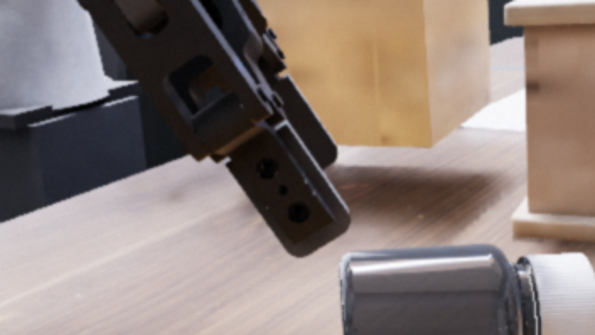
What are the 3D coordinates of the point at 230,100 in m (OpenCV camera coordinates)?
(-0.018, -0.018, 0.254)

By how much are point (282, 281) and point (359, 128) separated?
0.113 m

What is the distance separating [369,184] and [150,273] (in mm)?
174

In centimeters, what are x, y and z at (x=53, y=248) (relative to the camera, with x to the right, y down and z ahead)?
(-13.2, 4.4, 50.9)

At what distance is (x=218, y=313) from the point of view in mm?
407

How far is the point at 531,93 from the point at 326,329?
0.157 meters

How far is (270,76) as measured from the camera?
1.178ft

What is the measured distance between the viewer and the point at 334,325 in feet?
1.271

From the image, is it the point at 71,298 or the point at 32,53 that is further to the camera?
the point at 32,53

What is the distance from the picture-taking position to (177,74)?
0.282 meters

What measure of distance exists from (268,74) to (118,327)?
127 millimetres

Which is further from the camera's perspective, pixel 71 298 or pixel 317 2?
pixel 317 2

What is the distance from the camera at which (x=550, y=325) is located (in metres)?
0.313

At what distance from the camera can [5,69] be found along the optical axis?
2.911 ft

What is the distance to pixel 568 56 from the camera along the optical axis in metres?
0.448

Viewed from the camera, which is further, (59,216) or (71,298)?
(59,216)

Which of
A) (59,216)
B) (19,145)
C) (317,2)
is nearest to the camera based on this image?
(317,2)

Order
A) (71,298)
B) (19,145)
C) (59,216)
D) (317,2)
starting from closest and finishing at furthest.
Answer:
(71,298), (317,2), (59,216), (19,145)

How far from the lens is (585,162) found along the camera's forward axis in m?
0.457

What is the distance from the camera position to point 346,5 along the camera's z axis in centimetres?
49.9

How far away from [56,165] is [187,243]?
432mm

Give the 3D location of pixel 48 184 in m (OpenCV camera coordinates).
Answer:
(-0.235, 0.016, 0.888)

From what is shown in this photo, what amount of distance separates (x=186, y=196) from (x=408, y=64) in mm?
173
